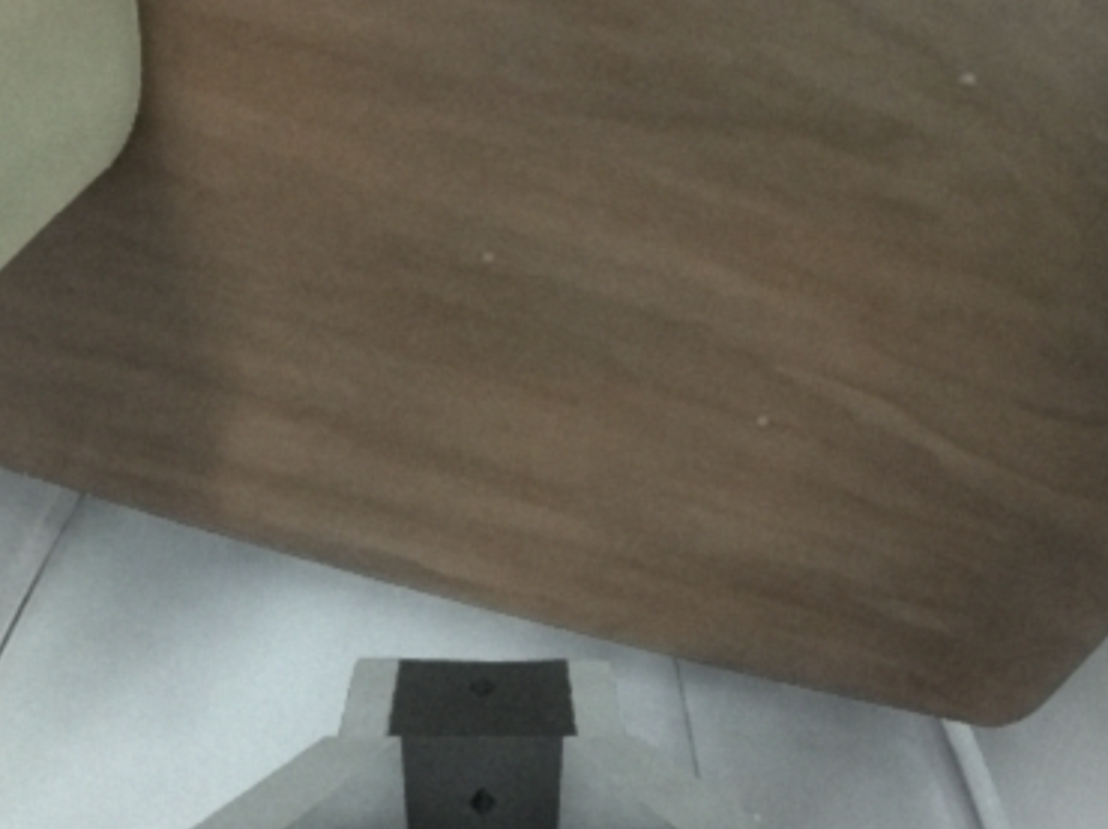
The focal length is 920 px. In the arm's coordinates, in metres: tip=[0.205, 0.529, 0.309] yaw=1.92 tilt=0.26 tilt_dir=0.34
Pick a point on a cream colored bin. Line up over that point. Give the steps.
Cream colored bin: at (34, 7)
Where the gripper would land: (491, 141)
Error right in the image ≈ -0.125 m
Error up in the image ≈ 0.068 m
Image right, in the arm's axes = (cos(yaw), sin(yaw)) = (cos(1.92), sin(1.92)) = (-0.342, 0.940)
Image up, in the arm's axes = (-sin(yaw), cos(yaw)) = (-0.940, -0.342)
Move = error right · image right + error up · image up = -0.125 · (-0.342, 0.940) + 0.068 · (-0.940, -0.342) = (-0.021, -0.141) m
New position = tip + move = (0.205, 0.529) + (-0.021, -0.141) = (0.184, 0.388) m
Distance to move = √((-0.021)² + (-0.141)²) = 0.143 m
Lined up to begin with (within 0.02 m)? 0.143 ≥ 0.02, so no
